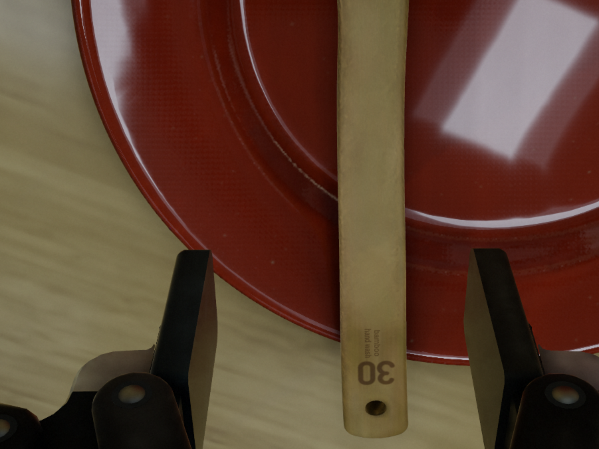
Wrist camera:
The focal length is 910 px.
### What's the distance to the spot at pixel (568, 224) from the camera position? Tell me briefly.
31.5 centimeters or so.

### Let me know whether the spot at pixel (573, 447) is farther from the camera than 29 centimeters.
nope

### What is the depth value of the spot at pixel (488, 84)? Tell me briefly.
Estimated at 28.7 centimeters.

### Quick one: depth of the spot at pixel (360, 235)? Tell me briefly.
Close to 28.5 centimeters.

### Estimate depth: the spot at pixel (262, 265). Tell me briefly.
Roughly 30.8 centimeters from the viewpoint.

### How far does the camera sit from the spot at pixel (467, 158)? Answer in a sentence.
The camera is 30.3 centimeters from the spot at pixel (467, 158).

